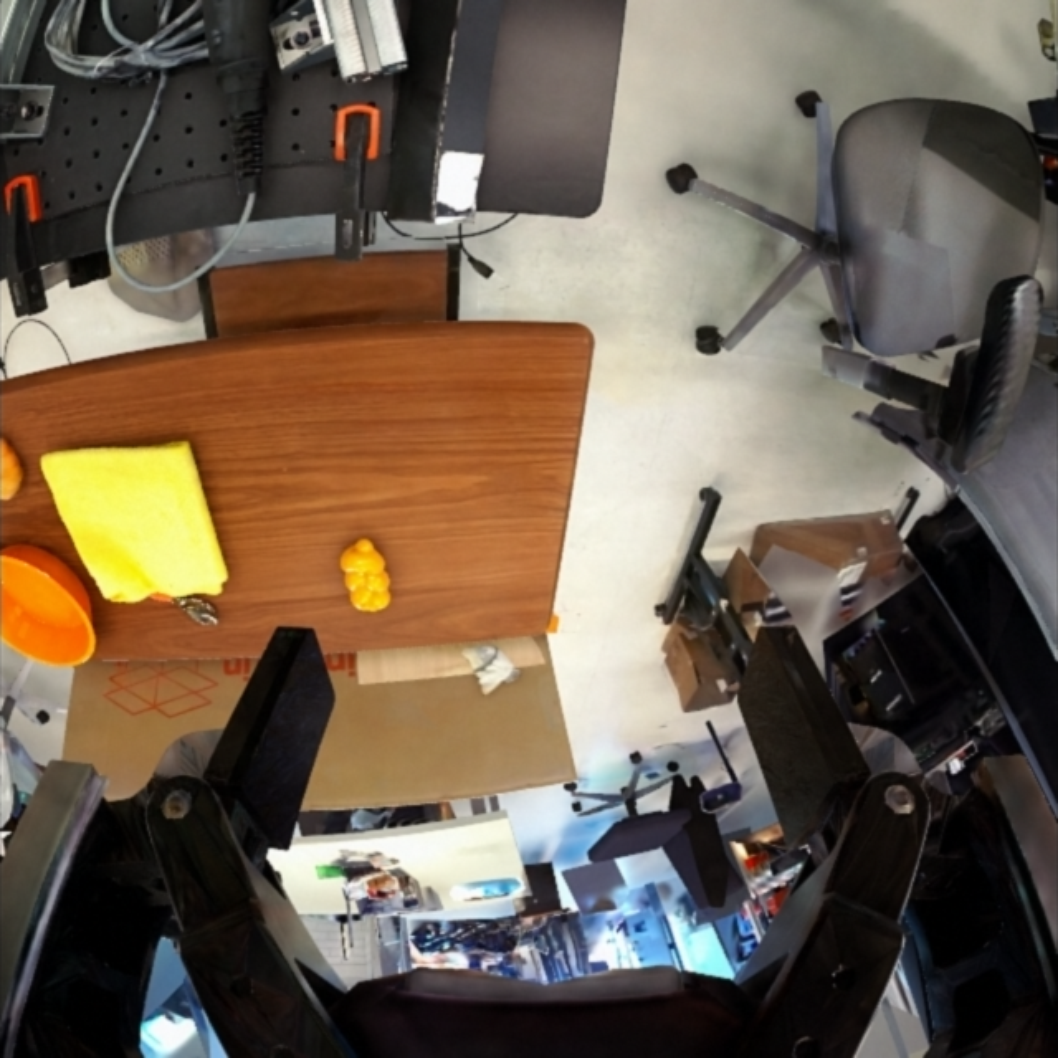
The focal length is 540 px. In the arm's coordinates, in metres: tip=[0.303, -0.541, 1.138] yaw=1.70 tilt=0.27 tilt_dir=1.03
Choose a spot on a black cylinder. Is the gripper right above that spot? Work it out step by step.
Black cylinder: pixel (238, 42)
Where the gripper would land: (417, 201)
Offset right in the picture: about -0.111 m
Offset up in the picture: about 0.183 m
Picture right, in the arm's axes = (cos(yaw), sin(yaw)) = (cos(1.70), sin(1.70)) = (-0.129, 0.992)
Picture up, in the arm's axes = (-sin(yaw), cos(yaw)) = (-0.992, -0.129)
Move = offset right * picture right + offset up * picture up = -0.111 * (-0.129, 0.992) + 0.183 * (-0.992, -0.129) = (-0.167, -0.134) m
Target = tip + move = (0.303, -0.541) + (-0.167, -0.134) = (0.136, -0.675) m
Length of the move = sqrt((-0.167)^2 + (-0.134)^2) = 0.214 m
Lined up (within 0.02 m)? 0.214 >= 0.02, so no
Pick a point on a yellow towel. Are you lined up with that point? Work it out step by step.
Yellow towel: pixel (109, 509)
Where the gripper would land: (417, 201)
Offset right in the picture: about -0.306 m
Offset up in the picture: about -0.131 m
Picture right, in the arm's axes = (cos(yaw), sin(yaw)) = (cos(1.70), sin(1.70)) = (-0.129, 0.992)
Picture up, in the arm's axes = (-sin(yaw), cos(yaw)) = (-0.992, -0.129)
Move = offset right * picture right + offset up * picture up = -0.306 * (-0.129, 0.992) + (-0.131) * (-0.992, -0.129) = (0.169, -0.287) m
Target = tip + move = (0.303, -0.541) + (0.169, -0.287) = (0.472, -0.828) m
Length of the move = sqrt(0.169^2 + (-0.287)^2) = 0.333 m
Lined up (within 0.02 m)? 0.333 >= 0.02, so no
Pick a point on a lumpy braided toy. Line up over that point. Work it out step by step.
Lumpy braided toy: pixel (366, 561)
Where the gripper would land: (417, 201)
Offset right in the picture: about -0.086 m
Offset up in the picture: about -0.219 m
Picture right, in the arm's axes = (cos(yaw), sin(yaw)) = (cos(1.70), sin(1.70)) = (-0.129, 0.992)
Picture up, in the arm's axes = (-sin(yaw), cos(yaw)) = (-0.992, -0.129)
Move = offset right * picture right + offset up * picture up = -0.086 * (-0.129, 0.992) + (-0.219) * (-0.992, -0.129) = (0.228, -0.057) m
Target = tip + move = (0.303, -0.541) + (0.228, -0.057) = (0.531, -0.598) m
Length of the move = sqrt(0.228^2 + (-0.057)^2) = 0.235 m
Lined up before the move (within 0.02 m)? 0.235 >= 0.02, so no
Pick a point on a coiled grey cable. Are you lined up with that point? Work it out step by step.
Coiled grey cable: pixel (131, 68)
Where the gripper would land: (417, 201)
Offset right in the picture: about -0.191 m
Offset up in the picture: about 0.193 m
Picture right, in the arm's axes = (cos(yaw), sin(yaw)) = (cos(1.70), sin(1.70)) = (-0.129, 0.992)
Picture up, in the arm's axes = (-sin(yaw), cos(yaw)) = (-0.992, -0.129)
Move = offset right * picture right + offset up * picture up = -0.191 * (-0.129, 0.992) + 0.193 * (-0.992, -0.129) = (-0.167, -0.214) m
Target = tip + move = (0.303, -0.541) + (-0.167, -0.214) = (0.136, -0.755) m
Length of the move = sqrt((-0.167)^2 + (-0.214)^2) = 0.271 m
Lined up (within 0.02 m)? 0.271 >= 0.02, so no
